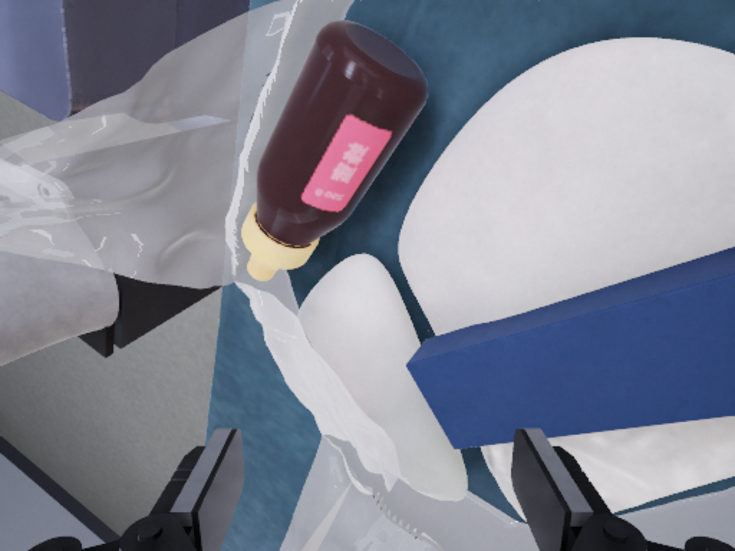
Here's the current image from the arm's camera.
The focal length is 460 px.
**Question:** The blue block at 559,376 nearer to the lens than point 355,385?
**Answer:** Yes

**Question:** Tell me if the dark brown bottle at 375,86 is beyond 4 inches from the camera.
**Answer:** Yes

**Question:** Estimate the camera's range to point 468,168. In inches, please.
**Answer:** 8.4

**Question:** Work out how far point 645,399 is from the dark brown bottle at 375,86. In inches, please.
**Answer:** 6.3

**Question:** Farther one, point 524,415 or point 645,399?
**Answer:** point 524,415

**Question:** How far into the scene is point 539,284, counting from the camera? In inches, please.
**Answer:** 7.9

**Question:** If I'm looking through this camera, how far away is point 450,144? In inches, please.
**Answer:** 9.1

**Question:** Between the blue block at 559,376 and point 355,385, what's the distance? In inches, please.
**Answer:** 4.8

